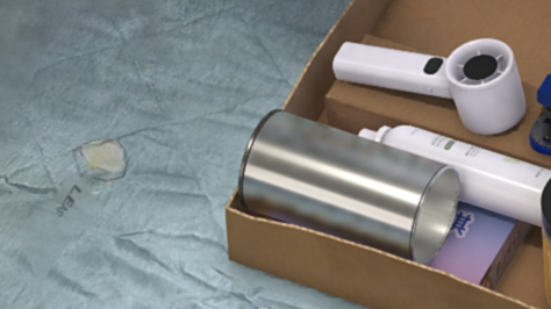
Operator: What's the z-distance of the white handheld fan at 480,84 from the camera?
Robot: Depth: 277 centimeters.
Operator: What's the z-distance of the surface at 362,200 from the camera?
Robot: Depth: 272 centimeters.
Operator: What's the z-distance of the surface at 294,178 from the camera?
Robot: Depth: 274 centimeters.
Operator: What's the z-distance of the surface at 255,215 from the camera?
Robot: Depth: 285 centimeters.
